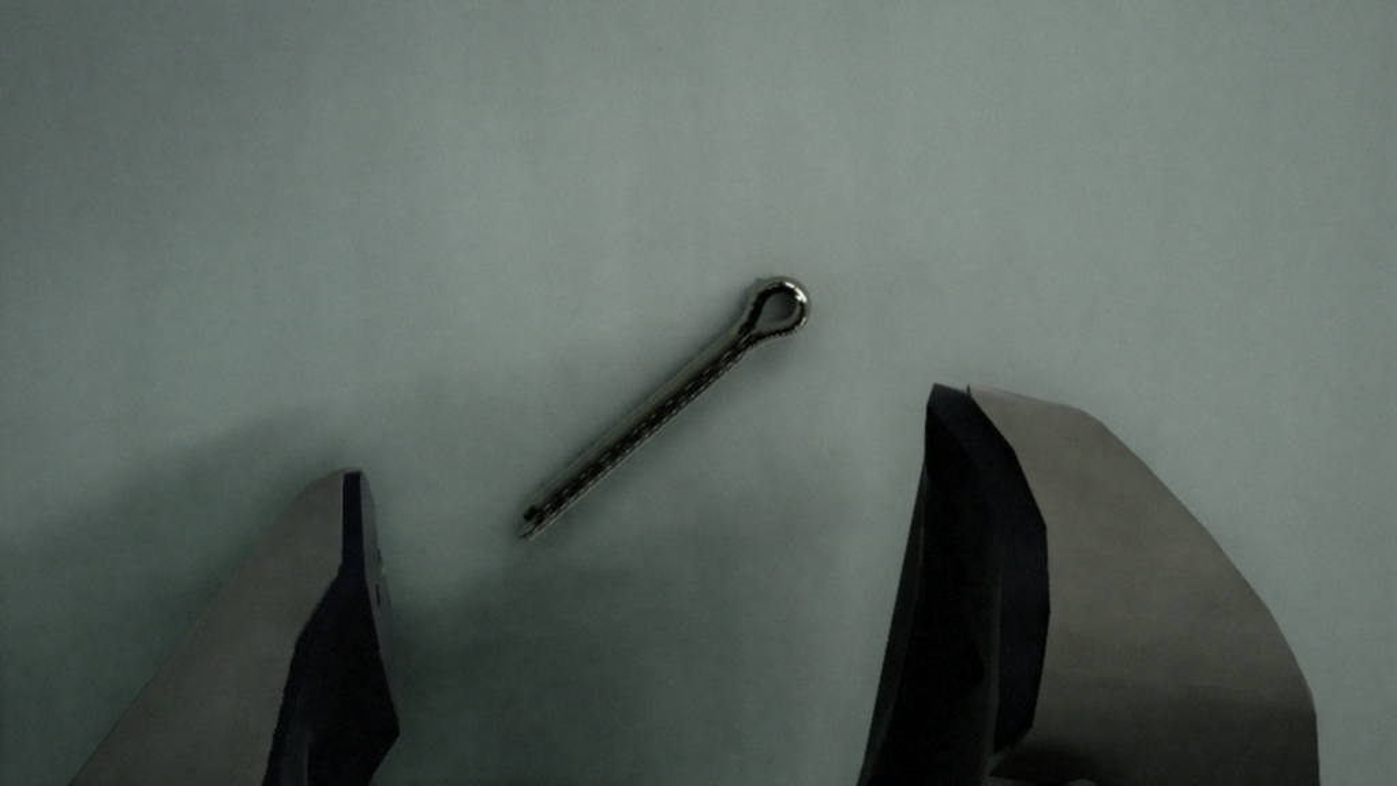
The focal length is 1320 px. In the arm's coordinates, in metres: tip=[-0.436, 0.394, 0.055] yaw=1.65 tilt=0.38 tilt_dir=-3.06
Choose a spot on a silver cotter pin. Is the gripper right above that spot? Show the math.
Silver cotter pin: pixel (711, 366)
Where the gripper would land: (637, 449)
Offset right in the picture ~ 0.008 m
Offset up in the picture ~ 0.010 m
Picture right, in the arm's axes = (cos(yaw), sin(yaw)) = (cos(1.65), sin(1.65)) = (-0.079, 0.997)
Picture up, in the arm's axes = (-sin(yaw), cos(yaw)) = (-0.997, -0.079)
Move = offset right * picture right + offset up * picture up = 0.008 * (-0.079, 0.997) + 0.010 * (-0.997, -0.079) = (-0.011, 0.007) m
Goal = tip + move = (-0.436, 0.394) + (-0.011, 0.007) = (-0.447, 0.401) m
Length of the move = sqrt((-0.011)**2 + 0.007**2) = 0.013 m
Lined up (within 0.02 m)? 0.013 < 0.02, so yes
